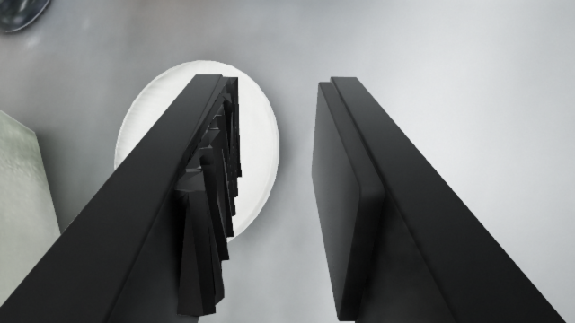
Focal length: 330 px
1. Distance from camera: which is greater, the spot at 453,250 or the spot at 90,185?
That's the spot at 90,185.
2. Distance from camera: which is greater, the spot at 541,59 or the spot at 222,214?
That's the spot at 541,59.
3. What is the direct line distance between the spot at 358,3 and the spot at 306,236?
It comes to 10.2 cm.
